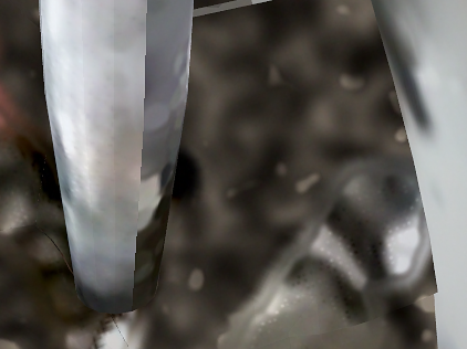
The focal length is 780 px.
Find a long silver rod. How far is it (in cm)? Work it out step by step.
Pixel: (105, 95)
Edge pixels: (51, 132), (181, 132)
Apparent size = 181 − 51 = 130 px
Physical size ≈ 1.6 cm
Depth = focal length × physical size / apparent size = 780 × 1.6 / 130 = 9.6 cm
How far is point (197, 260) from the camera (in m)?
0.124
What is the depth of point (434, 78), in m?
0.104
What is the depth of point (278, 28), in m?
0.114
